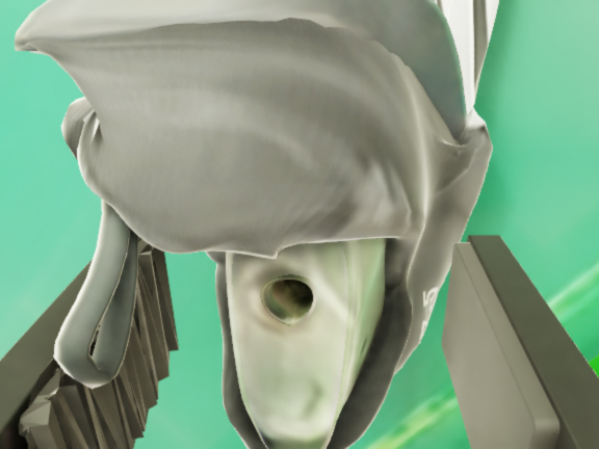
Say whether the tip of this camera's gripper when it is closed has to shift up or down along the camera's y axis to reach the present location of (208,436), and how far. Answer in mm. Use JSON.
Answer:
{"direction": "down", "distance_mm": 84}

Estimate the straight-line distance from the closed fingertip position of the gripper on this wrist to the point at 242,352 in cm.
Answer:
1.8

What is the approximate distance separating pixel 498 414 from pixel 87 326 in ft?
0.190

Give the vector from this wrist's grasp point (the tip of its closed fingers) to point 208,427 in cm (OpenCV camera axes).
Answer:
(-4.4, 7.9, 12.6)

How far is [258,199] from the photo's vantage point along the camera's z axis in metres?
0.071

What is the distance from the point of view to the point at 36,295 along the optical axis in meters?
0.235

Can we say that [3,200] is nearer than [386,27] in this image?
No

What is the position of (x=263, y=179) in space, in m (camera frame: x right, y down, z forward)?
(-0.005, -0.007, 0.072)

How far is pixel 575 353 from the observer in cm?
6.6

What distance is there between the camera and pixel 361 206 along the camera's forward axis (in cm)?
7.9

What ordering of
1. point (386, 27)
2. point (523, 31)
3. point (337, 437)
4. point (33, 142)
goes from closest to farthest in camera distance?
point (386, 27) → point (337, 437) → point (523, 31) → point (33, 142)

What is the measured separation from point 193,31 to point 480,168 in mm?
86

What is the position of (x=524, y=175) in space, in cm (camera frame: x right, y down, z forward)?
(7.8, -1.7, 16.5)

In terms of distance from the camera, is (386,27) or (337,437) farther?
(337,437)

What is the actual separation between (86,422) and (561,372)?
0.215 feet

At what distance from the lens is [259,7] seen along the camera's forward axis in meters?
0.080

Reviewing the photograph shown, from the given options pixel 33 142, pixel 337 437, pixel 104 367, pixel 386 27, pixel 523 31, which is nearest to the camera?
pixel 104 367

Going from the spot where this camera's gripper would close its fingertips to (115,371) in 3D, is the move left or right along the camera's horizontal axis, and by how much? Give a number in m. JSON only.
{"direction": "left", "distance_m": 0.027}

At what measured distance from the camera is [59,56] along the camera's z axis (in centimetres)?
7.9

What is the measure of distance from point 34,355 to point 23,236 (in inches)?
7.04

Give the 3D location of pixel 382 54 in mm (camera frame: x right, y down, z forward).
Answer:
(15, -31, 88)

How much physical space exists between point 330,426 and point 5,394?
0.207ft

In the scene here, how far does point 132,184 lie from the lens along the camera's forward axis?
0.068m

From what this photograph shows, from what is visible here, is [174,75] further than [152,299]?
No

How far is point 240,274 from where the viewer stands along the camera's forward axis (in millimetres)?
96

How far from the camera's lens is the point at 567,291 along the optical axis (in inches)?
6.79

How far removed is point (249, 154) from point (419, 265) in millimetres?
72
